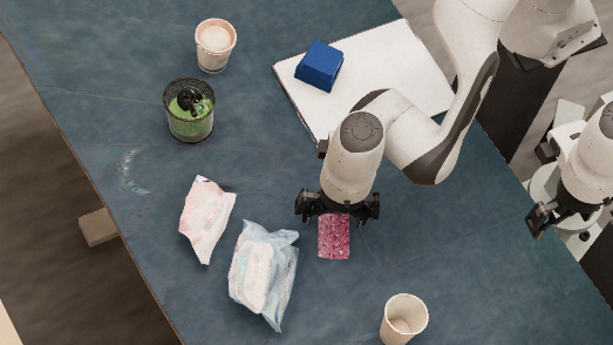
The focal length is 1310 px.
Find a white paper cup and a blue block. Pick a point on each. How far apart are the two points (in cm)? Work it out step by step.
White paper cup: at (208, 63), depth ≈ 243.8 cm
Blue block: at (322, 66), depth ≈ 244.9 cm
Difference across the image ≈ 21.4 cm
Depth difference = 244.9 − 243.8 = 1.1 cm
Distance = √(difference across the image² + depth difference²) = √(21.4² + 1.1²) = 21.4 cm
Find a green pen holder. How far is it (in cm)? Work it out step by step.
Pixel: (199, 132)
Opposite edges: (189, 76), (189, 144)
Apparent span = 144 − 76 = 68 px
Real span ≈ 12.6 cm
Depth = focal length × real span ÷ apparent span = 1310 × 12.6 ÷ 68 = 242.7 cm
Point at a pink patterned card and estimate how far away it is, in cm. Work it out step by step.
Pixel: (336, 242)
Opposite edges: (334, 213), (334, 259)
Apparent span = 259 − 213 = 46 px
Real span ≈ 8.7 cm
Depth = focal length × real span ÷ apparent span = 1310 × 8.7 ÷ 46 = 247.8 cm
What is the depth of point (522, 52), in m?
2.616
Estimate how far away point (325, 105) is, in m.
2.474
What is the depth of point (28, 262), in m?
2.958
